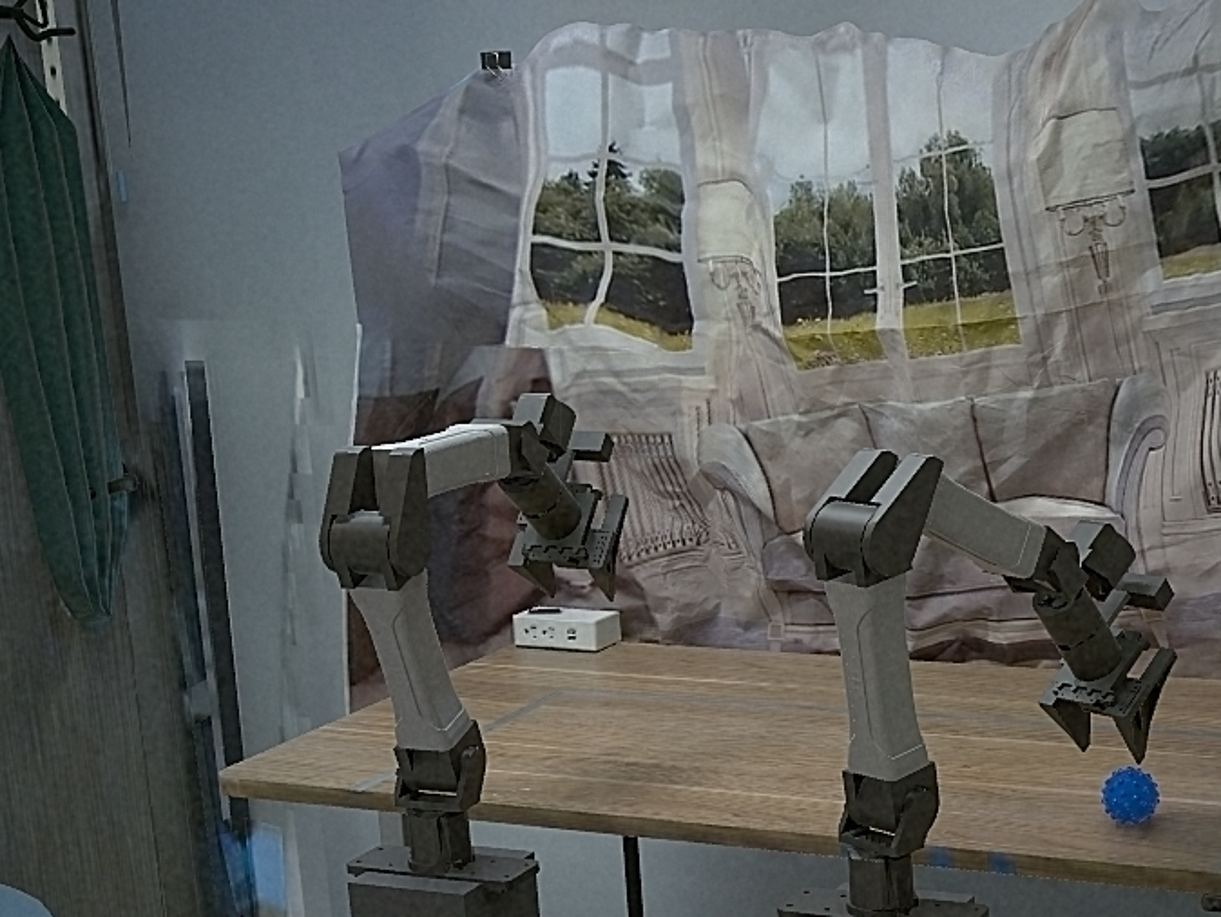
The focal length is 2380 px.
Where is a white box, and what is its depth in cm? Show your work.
Pixel: (589, 637)
Opposite edges: (512, 625), (621, 633)
Size in the image = sqrt((621 - 512)**2 + (633 - 625)**2) = 109 px
True size ~ 15.7 cm
Depth = focal length * true size / size in the image = 2380 * 15.7 / 109 = 342.8 cm
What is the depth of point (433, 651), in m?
2.41
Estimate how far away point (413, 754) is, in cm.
246.1
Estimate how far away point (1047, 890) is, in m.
4.11
